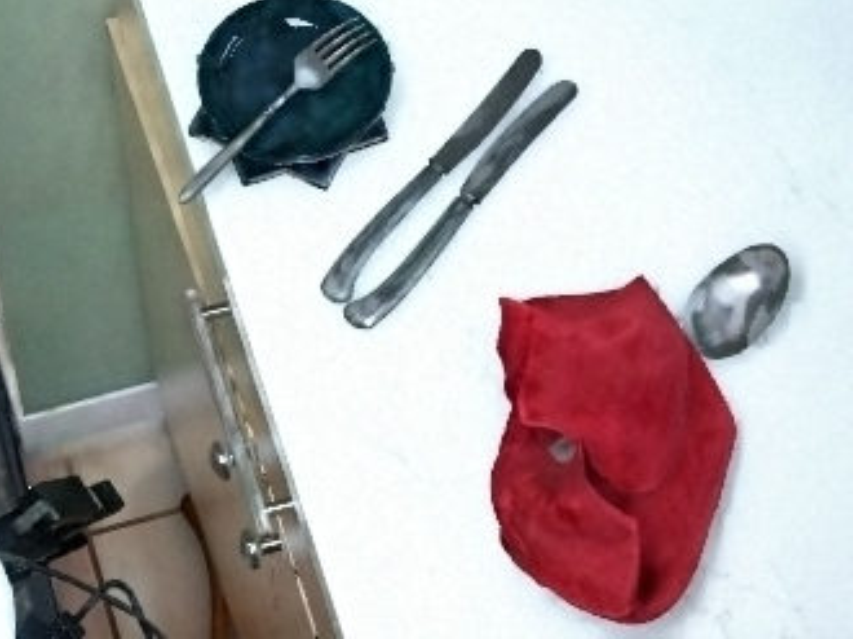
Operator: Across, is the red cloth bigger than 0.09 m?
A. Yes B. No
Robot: A. Yes
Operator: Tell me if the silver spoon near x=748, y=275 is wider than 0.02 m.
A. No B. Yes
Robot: B. Yes
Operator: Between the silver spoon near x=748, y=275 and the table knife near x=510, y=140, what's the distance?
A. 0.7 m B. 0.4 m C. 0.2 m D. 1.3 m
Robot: C. 0.2 m
